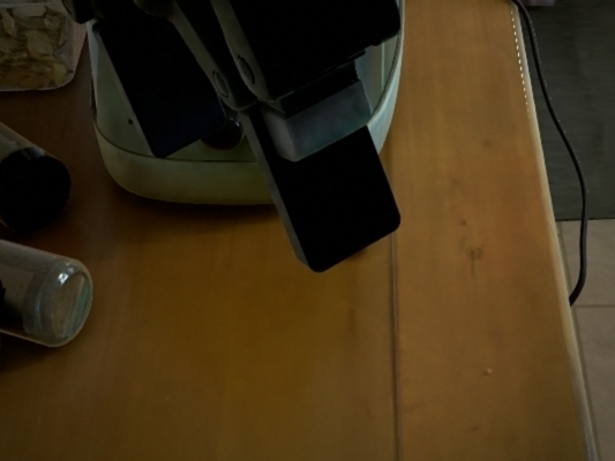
| more distant of pixel (409, 339) / the power cord located at (542, 83) | The power cord located at (542, 83) |
| pixel (449, 59) observed depth | 85.4 cm |
| pixel (355, 144) range from camera | 27.6 cm |
| spatial distance pixel (449, 59) to the power cord located at (542, 83) | 6.4 cm |
| pixel (282, 445) depth value | 62.4 cm |
| depth at pixel (1, 113) | 84.1 cm |
